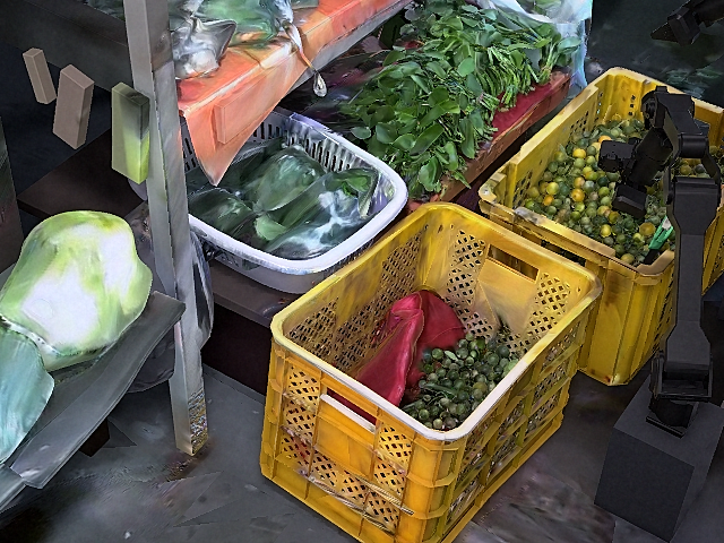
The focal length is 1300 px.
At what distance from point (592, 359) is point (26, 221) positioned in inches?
46.90

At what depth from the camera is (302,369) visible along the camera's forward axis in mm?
1962

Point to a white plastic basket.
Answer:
[273,270]

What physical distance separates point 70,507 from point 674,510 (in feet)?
3.246

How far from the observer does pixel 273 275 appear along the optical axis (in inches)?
82.71

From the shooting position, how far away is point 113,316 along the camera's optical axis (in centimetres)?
180.2

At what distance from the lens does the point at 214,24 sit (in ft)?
6.130

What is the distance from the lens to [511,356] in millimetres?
2346

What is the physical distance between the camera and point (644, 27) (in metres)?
3.299

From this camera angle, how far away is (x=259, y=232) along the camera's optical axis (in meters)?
2.099

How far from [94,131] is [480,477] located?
130.9 cm

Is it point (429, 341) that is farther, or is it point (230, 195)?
point (429, 341)

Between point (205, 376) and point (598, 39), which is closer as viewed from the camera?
point (205, 376)

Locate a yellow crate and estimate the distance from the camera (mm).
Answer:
[427, 496], 1944 mm

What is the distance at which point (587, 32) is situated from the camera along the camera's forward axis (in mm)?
2731

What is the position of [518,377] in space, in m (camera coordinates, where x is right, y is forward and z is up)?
(0.238, 1.975, -0.161)

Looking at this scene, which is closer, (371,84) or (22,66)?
(371,84)

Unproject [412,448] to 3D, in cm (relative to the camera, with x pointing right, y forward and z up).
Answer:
(7.3, 188.8, -25.8)

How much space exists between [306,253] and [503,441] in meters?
0.445
